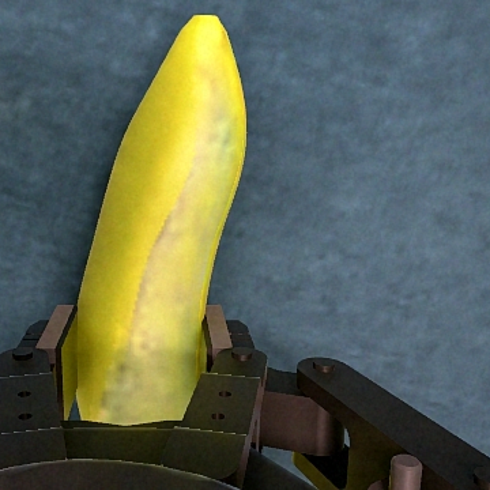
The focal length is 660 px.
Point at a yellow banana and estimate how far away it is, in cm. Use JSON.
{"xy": [129, 364], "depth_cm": 17.7}
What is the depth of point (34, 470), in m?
0.067
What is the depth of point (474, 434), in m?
0.230
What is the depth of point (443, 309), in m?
0.220
